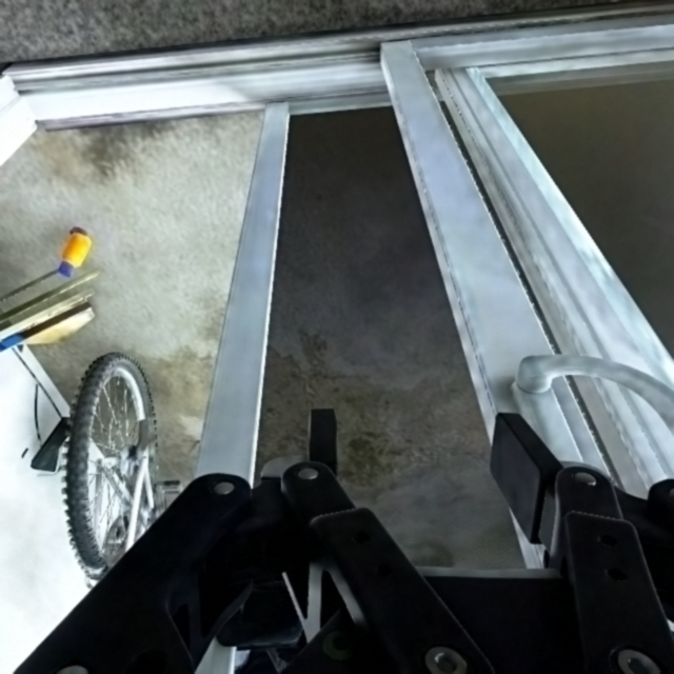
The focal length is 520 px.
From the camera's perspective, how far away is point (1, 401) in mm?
1573

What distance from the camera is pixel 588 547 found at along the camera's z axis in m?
0.091

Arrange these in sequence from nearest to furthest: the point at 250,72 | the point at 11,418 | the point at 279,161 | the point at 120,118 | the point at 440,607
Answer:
the point at 440,607
the point at 279,161
the point at 250,72
the point at 120,118
the point at 11,418

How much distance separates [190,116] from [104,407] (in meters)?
1.222

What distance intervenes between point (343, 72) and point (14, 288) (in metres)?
1.160

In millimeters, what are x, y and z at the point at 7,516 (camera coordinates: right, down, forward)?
(-985, 538, 1561)

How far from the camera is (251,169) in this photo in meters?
1.315

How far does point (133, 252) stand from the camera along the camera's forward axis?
4.842ft

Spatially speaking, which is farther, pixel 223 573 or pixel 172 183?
pixel 172 183

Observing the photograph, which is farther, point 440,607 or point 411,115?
point 411,115

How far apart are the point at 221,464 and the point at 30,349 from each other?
1563 millimetres

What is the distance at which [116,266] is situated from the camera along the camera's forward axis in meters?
1.509

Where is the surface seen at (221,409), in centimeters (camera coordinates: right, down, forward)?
(-11.2, 7.0, 50.7)

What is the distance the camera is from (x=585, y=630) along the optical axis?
0.244ft

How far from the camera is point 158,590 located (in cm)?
8.4

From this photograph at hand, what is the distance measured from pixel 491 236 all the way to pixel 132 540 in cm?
150.1

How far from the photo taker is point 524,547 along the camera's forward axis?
0.318 meters
